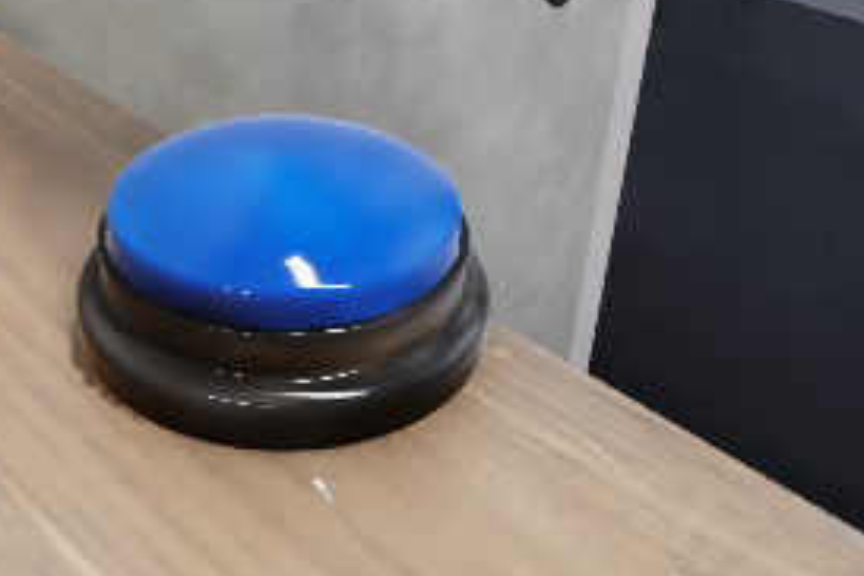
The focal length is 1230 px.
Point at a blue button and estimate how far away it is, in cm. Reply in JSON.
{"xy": [185, 276], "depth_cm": 22.8}
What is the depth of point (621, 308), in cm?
54.3
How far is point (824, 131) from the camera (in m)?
0.44
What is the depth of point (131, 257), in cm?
23.6
